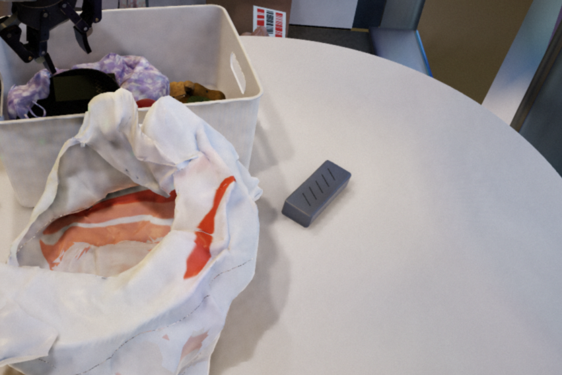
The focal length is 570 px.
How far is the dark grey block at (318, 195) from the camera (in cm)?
87.2
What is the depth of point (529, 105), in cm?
124.3
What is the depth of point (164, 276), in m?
0.594
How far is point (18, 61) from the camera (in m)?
0.982
